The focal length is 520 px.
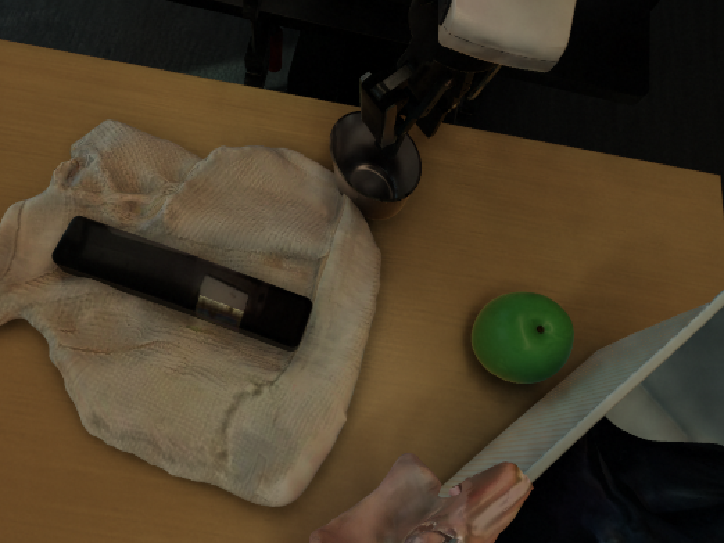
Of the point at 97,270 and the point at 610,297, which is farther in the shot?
the point at 610,297

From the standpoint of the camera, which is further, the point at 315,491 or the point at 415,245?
the point at 415,245

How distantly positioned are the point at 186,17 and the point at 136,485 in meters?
1.395

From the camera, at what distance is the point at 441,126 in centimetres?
54.5

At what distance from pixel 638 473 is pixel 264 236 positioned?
1.068ft

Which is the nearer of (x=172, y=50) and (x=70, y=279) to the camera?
(x=70, y=279)

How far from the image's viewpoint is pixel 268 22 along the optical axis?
0.579 meters

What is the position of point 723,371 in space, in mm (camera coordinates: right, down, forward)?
(269, 75, 401)

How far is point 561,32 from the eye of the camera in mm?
268

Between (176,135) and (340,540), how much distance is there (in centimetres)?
39.5

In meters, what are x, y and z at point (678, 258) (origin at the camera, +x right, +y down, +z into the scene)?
(0.312, -0.013, 0.531)

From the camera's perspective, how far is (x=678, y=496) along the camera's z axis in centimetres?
31.5

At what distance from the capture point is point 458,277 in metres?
0.493

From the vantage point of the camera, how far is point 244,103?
0.523m

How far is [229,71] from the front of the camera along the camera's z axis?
140.0 centimetres

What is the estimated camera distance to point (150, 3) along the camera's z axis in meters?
1.438

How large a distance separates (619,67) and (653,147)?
3.428 feet
